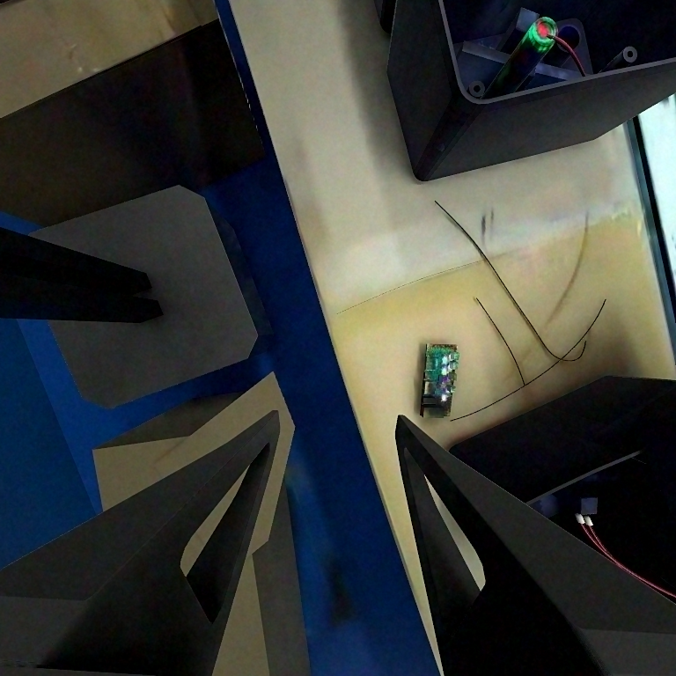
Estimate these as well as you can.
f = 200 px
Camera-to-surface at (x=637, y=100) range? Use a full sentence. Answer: The camera sees the surface at (x=637, y=100) at a depth of 16.5 centimetres.
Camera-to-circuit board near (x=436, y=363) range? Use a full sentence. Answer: The camera sees the circuit board near (x=436, y=363) at a depth of 20.8 centimetres.
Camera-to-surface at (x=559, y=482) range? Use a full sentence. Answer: The camera sees the surface at (x=559, y=482) at a depth of 14.1 centimetres.
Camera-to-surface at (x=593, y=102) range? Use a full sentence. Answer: The camera sees the surface at (x=593, y=102) at a depth of 15.3 centimetres.
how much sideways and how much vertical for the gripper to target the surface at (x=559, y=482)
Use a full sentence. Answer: The sideways and vertical offset from the gripper's axis to the surface at (x=559, y=482) is 15.4 centimetres right and 6.7 centimetres down.
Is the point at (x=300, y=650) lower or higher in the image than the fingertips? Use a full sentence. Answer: In the image, the point at (x=300, y=650) appears lower than the fingertips.
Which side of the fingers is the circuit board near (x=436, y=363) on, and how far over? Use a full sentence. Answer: The off-center distance of the circuit board near (x=436, y=363) from the gripper centerline is 9.9 centimetres right.
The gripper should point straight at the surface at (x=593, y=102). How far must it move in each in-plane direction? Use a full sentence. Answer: Along its own axes, the gripper should go toward the surface at (x=593, y=102) by 19.0 centimetres right and 18.8 centimetres up.
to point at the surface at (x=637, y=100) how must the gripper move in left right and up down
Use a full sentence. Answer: Getting the TCP in line with the surface at (x=637, y=100) takes 24.1 centimetres right and 19.8 centimetres up.
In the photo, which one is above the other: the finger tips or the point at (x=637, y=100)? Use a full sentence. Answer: In the photo, the point at (x=637, y=100) is above the finger tips.
